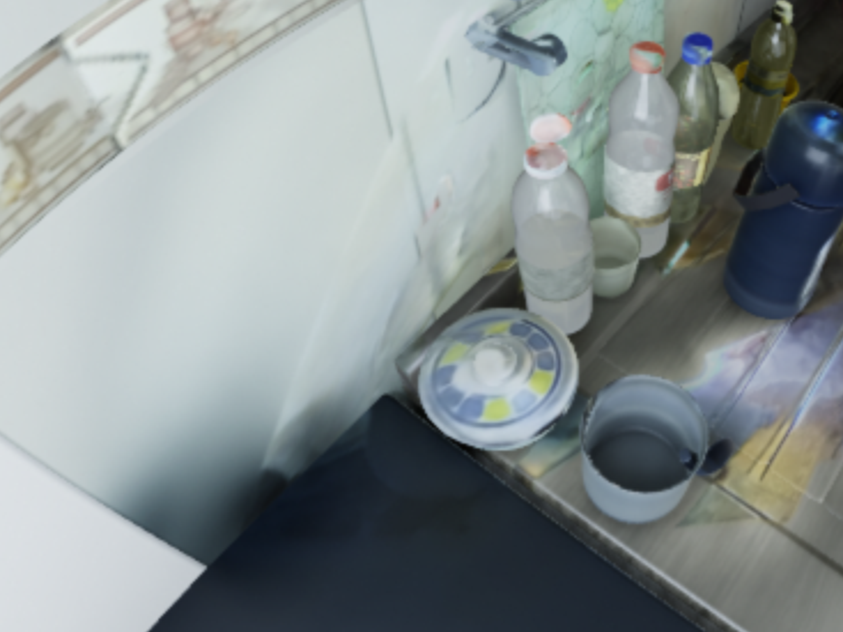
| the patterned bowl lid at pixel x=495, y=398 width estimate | 16.0 centimetres |
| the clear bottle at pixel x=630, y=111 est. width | 7.8 centimetres |
